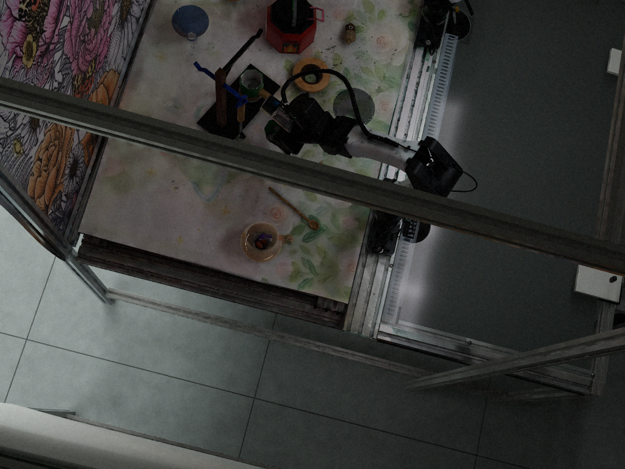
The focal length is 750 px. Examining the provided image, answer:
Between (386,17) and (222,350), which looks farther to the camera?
(222,350)

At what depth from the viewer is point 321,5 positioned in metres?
2.094

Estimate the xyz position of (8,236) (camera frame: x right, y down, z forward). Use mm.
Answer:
(-1065, 7, 2618)

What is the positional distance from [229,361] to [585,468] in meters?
1.306

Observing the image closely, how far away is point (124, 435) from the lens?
176.5cm

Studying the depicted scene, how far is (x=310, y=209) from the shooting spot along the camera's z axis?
1.944 m

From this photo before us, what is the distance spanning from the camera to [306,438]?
255.7 cm

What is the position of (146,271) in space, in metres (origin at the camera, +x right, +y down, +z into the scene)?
(-0.426, 0.095, 1.918)

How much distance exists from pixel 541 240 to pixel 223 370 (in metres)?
1.826

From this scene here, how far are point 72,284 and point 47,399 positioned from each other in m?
0.396

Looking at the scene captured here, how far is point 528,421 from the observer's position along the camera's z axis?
2653 mm

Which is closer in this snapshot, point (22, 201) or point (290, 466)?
point (22, 201)

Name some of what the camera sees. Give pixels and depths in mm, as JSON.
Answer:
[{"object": "dark grey octagonal container", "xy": [294, 24], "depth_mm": 1903}, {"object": "glossy container", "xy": [277, 237], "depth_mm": 1826}, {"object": "stove", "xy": [282, 44], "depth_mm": 1998}, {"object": "mill", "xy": [255, 90], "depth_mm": 1932}, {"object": "blue dripper", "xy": [199, 24], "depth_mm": 1994}]

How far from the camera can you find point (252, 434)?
2541 millimetres

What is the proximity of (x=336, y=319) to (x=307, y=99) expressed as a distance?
0.588 meters

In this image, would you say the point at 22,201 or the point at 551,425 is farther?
the point at 551,425

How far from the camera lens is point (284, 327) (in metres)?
2.643

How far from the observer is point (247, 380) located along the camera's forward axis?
2584 millimetres
